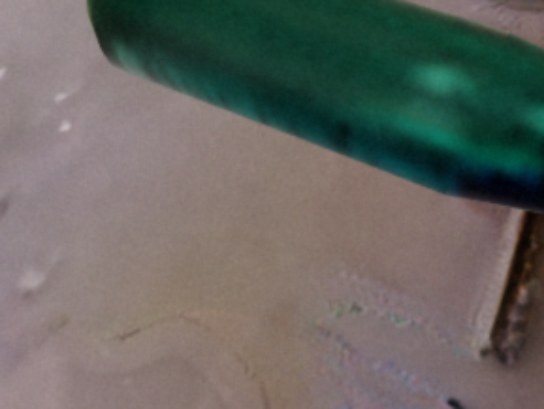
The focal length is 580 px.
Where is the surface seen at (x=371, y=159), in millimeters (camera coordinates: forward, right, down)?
(86, 15, -7)

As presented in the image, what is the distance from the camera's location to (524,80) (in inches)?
2.91

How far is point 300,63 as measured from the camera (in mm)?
81

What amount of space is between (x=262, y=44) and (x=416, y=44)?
0.84 inches

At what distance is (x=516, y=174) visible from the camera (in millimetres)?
76

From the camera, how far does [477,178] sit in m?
0.078

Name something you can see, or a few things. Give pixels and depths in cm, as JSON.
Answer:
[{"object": "green handled screwdriver", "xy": [302, 29], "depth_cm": 8.1}]

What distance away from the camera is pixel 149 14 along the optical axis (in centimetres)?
8.8

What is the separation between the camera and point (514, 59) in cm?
7.5

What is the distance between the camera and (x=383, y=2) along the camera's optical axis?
8.2 centimetres

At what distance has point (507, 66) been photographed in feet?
0.244

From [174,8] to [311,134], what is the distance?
2.8cm

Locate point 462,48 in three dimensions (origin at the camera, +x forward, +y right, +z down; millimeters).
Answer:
(76, 25, -21)
